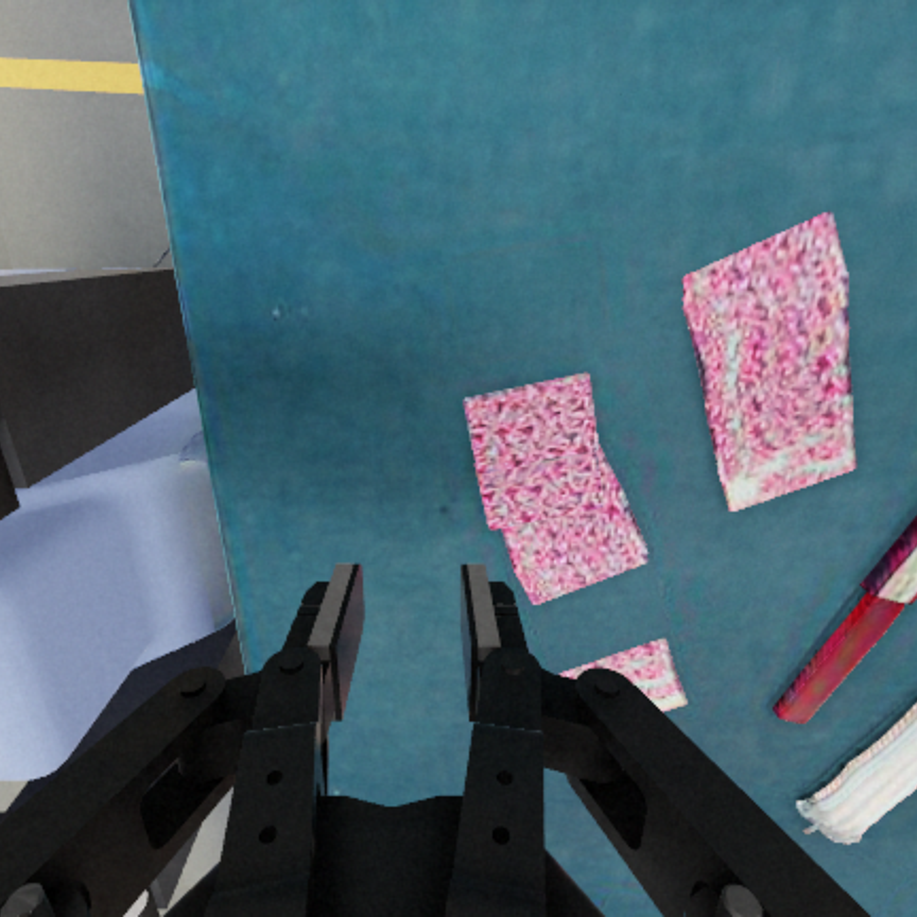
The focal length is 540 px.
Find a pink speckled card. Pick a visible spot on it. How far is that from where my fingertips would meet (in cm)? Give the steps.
Where the fingertips would meet: at (410, 605), depth: about 15.4 cm
Pink speckled card: at (493, 434), depth: about 37.9 cm
Forward = object depth - fingertip depth = 37.9 - 15.4 = 22.5 cm
Right of the fingertips: about 4.7 cm
Down from the fingertips: about -5.8 cm
Straight-line distance = sqrt(forward^2 + right^2 + down^2) = sqrt(22.5^2 + 4.7^2 + (-5.8)^2) = 23.7 cm
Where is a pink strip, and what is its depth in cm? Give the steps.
Position in the image: (610, 548)
Edges: (509, 551), (627, 502)
Size in pixels = sqrt((627 - 509)^2 + (551 - 502)^2) = 128 px
True size: about 9.4 cm
Depth = focal length * true size / size in pixels = 540 * 9.4 / 128 = 39.7 cm
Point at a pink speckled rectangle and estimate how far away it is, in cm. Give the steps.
Position in the image: (739, 327)
Edges: (746, 248), (792, 362)
Size in pixels = sqrt((792 - 746)^2 + (362 - 248)^2) = 123 px
True size: about 8.2 cm
Depth = focal length * true size / size in pixels = 540 * 8.2 / 123 = 36.0 cm
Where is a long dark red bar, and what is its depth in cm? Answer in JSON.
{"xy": [848, 650], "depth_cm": 43.6}
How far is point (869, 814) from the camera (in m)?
0.489
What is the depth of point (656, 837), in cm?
9.1
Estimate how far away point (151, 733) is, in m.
0.098
